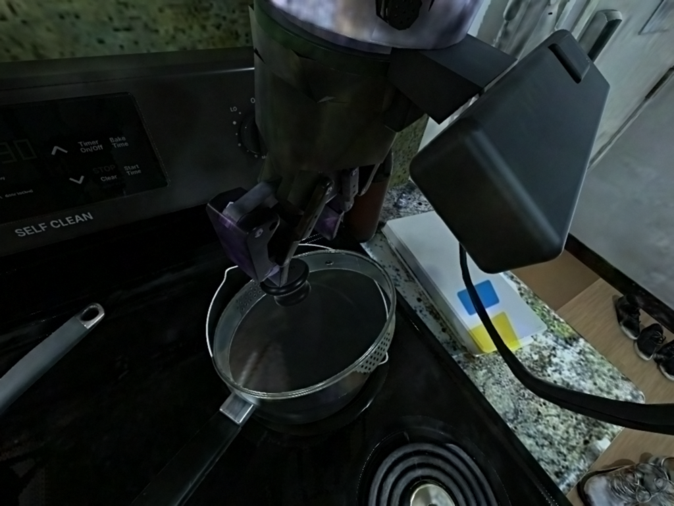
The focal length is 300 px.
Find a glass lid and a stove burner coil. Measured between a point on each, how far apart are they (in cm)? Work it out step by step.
Glass lid: at (297, 350), depth: about 26.4 cm
Stove burner coil: at (424, 497), depth: about 32.1 cm
Offset in the image plane: about 22.0 cm
Depth offset = 32.1 - 26.4 = 5.7 cm
Straight-line distance = sqrt(offset in the image plane^2 + depth offset^2) = sqrt(22.0^2 + 5.7^2) = 22.7 cm
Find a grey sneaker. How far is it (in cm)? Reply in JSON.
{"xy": [622, 485], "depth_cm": 106.0}
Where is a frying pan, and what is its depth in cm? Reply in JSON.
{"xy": [51, 351], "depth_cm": 30.8}
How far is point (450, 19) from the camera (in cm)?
8.9
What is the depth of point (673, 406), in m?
0.071
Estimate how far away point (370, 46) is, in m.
0.099
